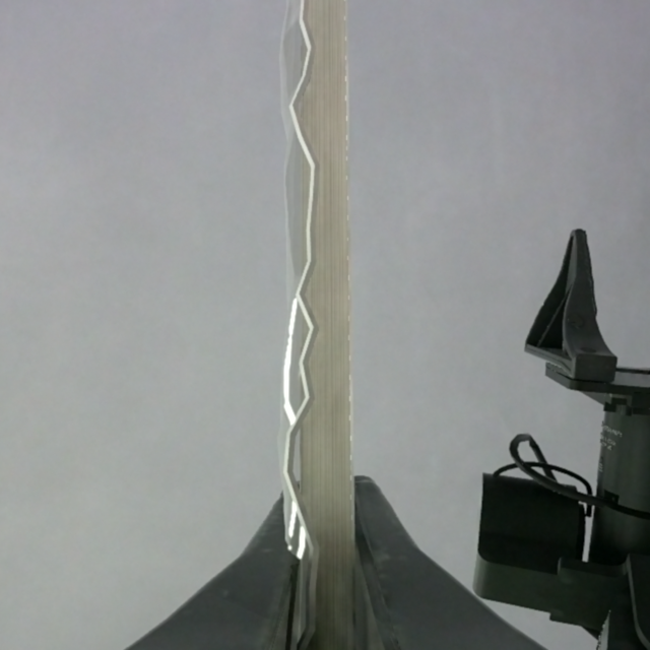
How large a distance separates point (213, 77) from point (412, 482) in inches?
14.43

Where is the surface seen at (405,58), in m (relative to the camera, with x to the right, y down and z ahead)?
(0.062, -0.203, 0.578)

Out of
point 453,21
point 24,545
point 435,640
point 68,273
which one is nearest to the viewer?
point 435,640

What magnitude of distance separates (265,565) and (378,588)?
0.053 feet

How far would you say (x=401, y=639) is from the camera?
0.075 m

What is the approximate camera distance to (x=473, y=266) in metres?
0.606

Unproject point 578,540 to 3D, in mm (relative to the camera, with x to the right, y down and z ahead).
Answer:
(142, 121, 425)

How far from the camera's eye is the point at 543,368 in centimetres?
62.0

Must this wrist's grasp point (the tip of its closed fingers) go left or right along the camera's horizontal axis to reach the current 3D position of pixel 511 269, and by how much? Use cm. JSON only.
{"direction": "right", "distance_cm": 14.8}

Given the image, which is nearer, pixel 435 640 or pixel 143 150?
pixel 435 640

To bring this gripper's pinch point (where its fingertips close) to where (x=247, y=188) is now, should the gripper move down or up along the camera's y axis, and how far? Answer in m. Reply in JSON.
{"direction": "up", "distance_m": 0.132}

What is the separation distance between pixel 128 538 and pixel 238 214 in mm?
297

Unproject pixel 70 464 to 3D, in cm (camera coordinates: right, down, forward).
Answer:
(-21.7, 11.9, 64.8)

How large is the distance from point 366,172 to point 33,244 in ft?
0.901

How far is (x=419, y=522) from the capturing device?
648mm

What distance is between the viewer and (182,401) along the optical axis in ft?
2.081

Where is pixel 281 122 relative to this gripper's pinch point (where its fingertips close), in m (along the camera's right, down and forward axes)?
(-0.035, -0.182, 0.453)

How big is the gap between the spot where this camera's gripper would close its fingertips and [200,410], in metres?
0.512

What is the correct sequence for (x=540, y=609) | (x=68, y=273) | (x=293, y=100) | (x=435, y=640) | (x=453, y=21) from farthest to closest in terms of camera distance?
(x=68, y=273) → (x=453, y=21) → (x=540, y=609) → (x=293, y=100) → (x=435, y=640)

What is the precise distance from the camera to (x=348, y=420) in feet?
0.352

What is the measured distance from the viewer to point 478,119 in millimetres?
585

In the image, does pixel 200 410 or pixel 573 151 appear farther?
pixel 200 410

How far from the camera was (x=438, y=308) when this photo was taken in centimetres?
61.3

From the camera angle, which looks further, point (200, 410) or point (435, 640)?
point (200, 410)

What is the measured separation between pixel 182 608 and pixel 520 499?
1.228ft

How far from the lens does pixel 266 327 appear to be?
0.620 metres

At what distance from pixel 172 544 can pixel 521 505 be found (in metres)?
0.347
